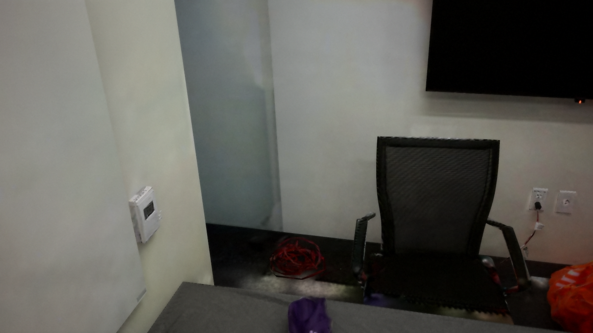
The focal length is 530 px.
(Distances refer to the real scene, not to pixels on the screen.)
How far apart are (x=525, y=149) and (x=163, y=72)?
67.52 inches

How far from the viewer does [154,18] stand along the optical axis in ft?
4.370

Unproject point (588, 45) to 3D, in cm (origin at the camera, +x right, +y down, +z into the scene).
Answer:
(111.4, -46.4, 202.4)

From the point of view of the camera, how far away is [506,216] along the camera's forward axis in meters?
2.569

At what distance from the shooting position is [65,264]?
1045 mm

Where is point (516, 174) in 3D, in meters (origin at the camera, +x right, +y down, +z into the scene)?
(1.021, 0.038, 2.461)

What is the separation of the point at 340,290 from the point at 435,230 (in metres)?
0.727

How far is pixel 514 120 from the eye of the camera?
7.716 ft

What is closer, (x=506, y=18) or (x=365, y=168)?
(x=506, y=18)

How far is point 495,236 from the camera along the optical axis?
2.631m

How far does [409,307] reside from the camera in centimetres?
185.3

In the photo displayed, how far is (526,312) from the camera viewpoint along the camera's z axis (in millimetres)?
2452

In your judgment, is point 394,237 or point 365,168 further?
point 365,168

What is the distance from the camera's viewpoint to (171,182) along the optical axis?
1488 millimetres

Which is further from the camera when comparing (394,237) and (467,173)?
(394,237)

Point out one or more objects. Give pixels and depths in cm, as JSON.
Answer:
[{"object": "chair", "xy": [421, 272], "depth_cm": 202.7}]

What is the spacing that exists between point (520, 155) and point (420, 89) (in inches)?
21.56

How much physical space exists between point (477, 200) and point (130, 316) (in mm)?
1309
